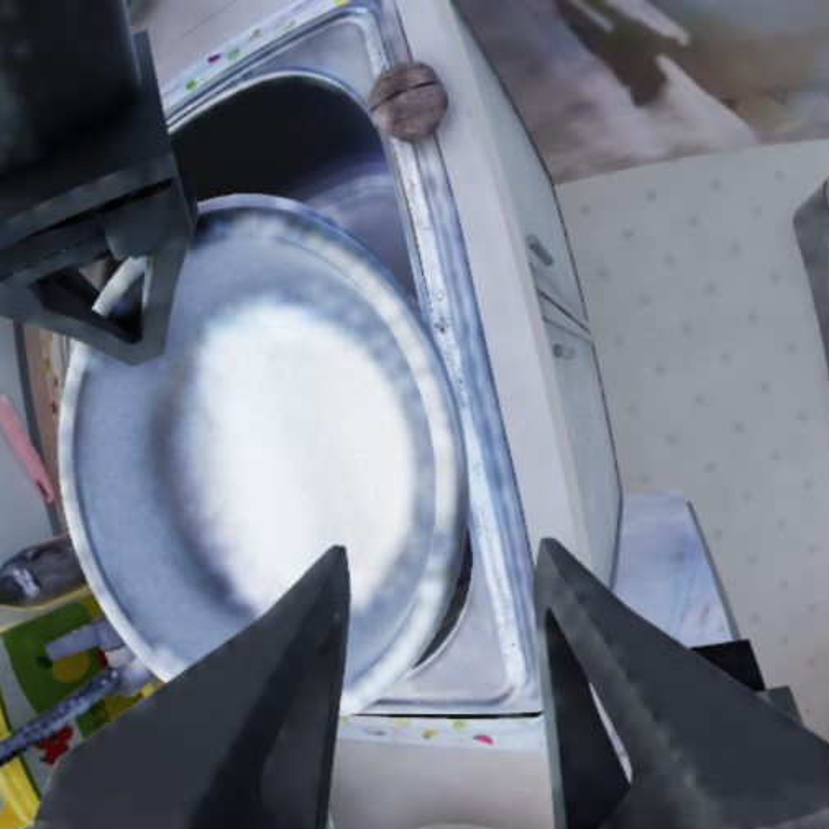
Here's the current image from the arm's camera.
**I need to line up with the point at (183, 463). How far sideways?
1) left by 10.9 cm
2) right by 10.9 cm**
1

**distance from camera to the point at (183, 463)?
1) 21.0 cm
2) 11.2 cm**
1

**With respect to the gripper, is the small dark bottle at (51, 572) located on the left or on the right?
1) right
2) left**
2

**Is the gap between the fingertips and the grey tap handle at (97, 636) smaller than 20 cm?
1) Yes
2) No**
2

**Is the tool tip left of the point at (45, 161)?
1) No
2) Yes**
1

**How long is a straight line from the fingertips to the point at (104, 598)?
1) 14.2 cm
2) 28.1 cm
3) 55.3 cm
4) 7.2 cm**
1

